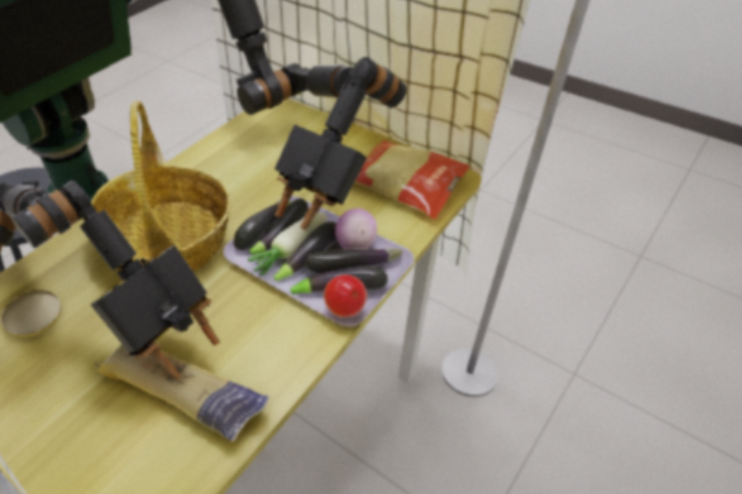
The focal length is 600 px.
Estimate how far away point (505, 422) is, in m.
1.660
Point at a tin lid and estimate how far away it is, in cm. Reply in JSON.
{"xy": [36, 307], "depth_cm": 104.3}
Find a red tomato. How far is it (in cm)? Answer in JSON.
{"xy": [337, 301], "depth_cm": 95.5}
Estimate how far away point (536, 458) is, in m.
1.585
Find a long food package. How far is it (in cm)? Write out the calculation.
Location: (200, 394)
Edge pixels: (106, 359), (250, 418)
Size in the image = sqrt((250 - 106)^2 + (418 - 359)^2) = 156 px
Physical size ≈ 24.0 cm
Depth = focal length * physical size / size in the image = 600 * 24.0 / 156 = 92.3 cm
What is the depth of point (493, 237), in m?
2.168
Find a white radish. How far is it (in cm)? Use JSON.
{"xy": [295, 239], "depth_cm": 108.2}
